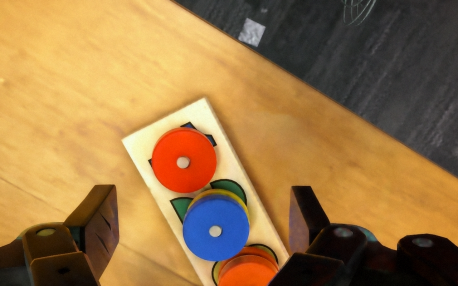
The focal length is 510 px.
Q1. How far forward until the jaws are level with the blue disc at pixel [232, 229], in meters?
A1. 0.090m

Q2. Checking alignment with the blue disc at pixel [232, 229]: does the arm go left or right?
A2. Right

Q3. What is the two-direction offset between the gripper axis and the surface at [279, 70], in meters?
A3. Right 0.037m and up 0.028m

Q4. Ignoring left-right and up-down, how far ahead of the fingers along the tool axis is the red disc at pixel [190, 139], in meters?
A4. 0.103m

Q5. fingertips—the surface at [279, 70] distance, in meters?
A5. 0.136m

